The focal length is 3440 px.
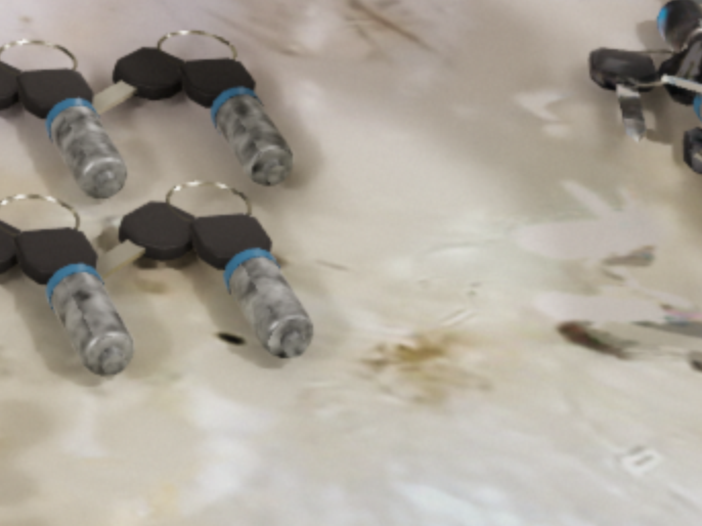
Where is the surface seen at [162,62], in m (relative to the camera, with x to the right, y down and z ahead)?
(-0.053, -0.057, 0.978)

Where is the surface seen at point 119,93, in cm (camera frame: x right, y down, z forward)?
(-6.5, -4.7, 96.3)

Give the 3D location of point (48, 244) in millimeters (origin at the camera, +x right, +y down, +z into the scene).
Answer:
(-78, -5, 885)

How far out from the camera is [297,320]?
86.6 centimetres

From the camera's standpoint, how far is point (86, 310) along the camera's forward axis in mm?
855

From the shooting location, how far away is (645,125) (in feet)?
3.23

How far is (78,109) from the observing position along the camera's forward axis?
3.071 ft

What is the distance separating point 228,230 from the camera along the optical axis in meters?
0.90

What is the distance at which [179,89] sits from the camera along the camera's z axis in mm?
972

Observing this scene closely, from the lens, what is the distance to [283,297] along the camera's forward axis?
2.857 ft

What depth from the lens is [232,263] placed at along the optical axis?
887 millimetres

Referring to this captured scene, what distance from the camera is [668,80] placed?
3.202 ft
